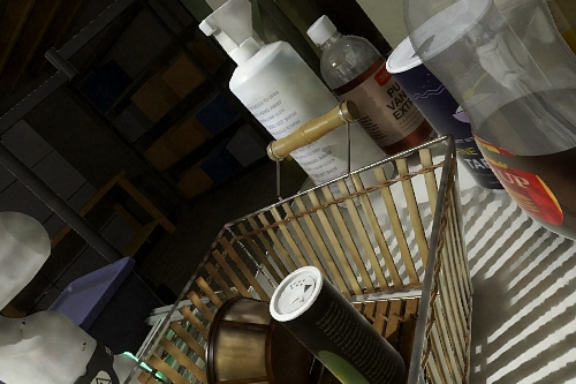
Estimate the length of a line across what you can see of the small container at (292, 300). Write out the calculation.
True span ~ 3.9 cm
Edges: (318, 359), (361, 315)
Span in pixels = sqrt((361 - 318)**2 + (359 - 315)**2) = 62 px
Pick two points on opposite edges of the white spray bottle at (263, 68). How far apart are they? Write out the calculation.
True span ~ 7.9 cm
Edges: (235, 94), (290, 45)
Span in pixels = sqrt((290 - 235)**2 + (94 - 45)**2) = 74 px
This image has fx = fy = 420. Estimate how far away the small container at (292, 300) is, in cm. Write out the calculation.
Distance = focal length * true span / span in pixels = 420 * 3.9 / 62 = 26.4 cm
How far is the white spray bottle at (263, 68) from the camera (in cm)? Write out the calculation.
Distance = focal length * true span / span in pixels = 420 * 7.9 / 74 = 44.8 cm
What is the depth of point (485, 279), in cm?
29.0
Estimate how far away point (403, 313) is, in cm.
31.9
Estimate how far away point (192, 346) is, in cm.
36.4
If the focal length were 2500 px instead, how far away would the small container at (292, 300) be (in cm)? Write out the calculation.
Distance = focal length * true span / span in pixels = 2500 * 3.9 / 62 = 157.3 cm
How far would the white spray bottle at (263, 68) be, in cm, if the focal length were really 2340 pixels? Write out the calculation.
Distance = focal length * true span / span in pixels = 2340 * 7.9 / 74 = 249.8 cm
